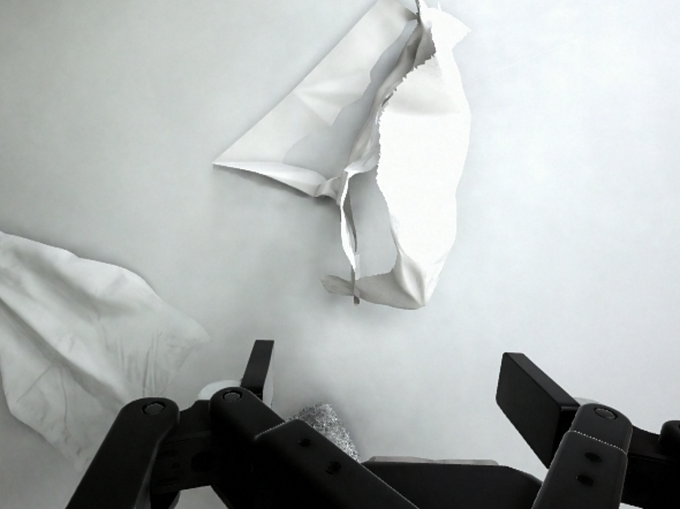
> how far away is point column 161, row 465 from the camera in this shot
3.8 inches.
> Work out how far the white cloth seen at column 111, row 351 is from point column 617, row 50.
17.3 inches.
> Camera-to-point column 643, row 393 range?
11.5 inches.
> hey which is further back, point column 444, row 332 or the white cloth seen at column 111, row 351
The white cloth seen at column 111, row 351.
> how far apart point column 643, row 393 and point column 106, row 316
16.5 inches.
